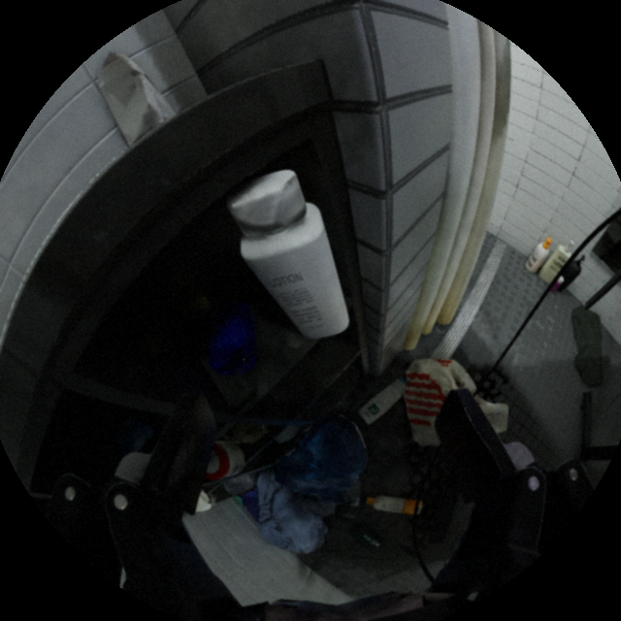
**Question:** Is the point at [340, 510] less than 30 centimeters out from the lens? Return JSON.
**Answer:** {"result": false}

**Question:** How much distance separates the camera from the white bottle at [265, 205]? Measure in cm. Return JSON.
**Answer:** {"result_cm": 13.5}

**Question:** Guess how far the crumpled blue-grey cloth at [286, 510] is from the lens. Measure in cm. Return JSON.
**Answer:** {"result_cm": 59.2}

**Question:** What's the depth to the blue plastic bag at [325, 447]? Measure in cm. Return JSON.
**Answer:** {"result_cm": 59.0}

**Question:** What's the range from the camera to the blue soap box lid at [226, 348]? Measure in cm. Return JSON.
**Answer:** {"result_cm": 30.8}

